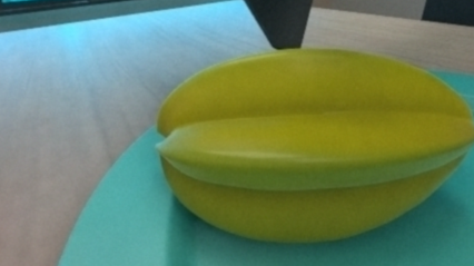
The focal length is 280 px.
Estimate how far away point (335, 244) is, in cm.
8.7
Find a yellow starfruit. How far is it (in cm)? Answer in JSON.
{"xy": [388, 139], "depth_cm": 6.7}
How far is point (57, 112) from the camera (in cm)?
20.1
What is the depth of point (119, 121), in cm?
18.2
